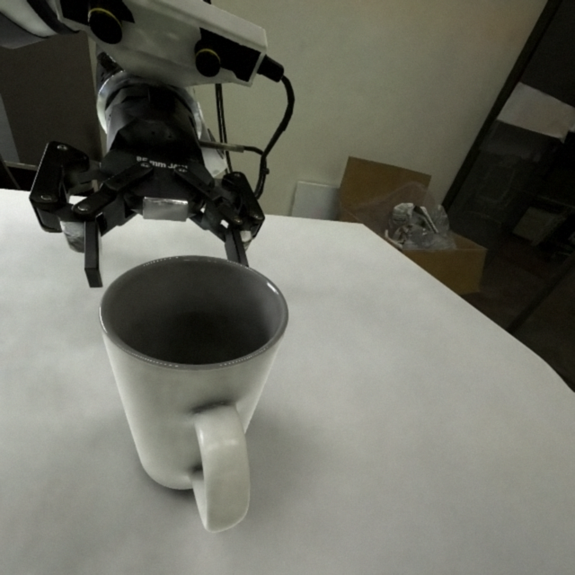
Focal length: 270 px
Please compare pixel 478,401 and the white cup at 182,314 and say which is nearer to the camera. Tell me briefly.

The white cup at 182,314, it seems.

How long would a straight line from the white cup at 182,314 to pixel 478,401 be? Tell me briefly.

~12.5 inches

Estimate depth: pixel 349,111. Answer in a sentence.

The camera is 62.5 inches from pixel 349,111.

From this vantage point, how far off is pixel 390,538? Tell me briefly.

Depth: 7.0 inches.

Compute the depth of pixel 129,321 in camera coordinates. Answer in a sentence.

I'd say 5.6 inches.

